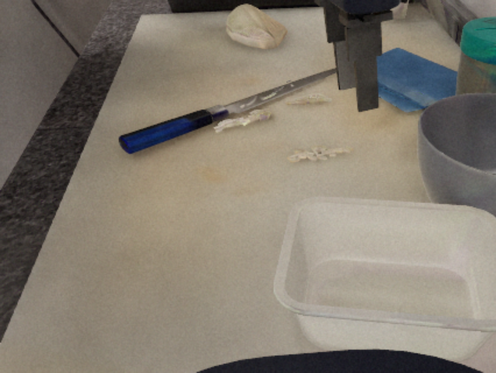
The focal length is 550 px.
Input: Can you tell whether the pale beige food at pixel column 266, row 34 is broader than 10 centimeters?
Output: No
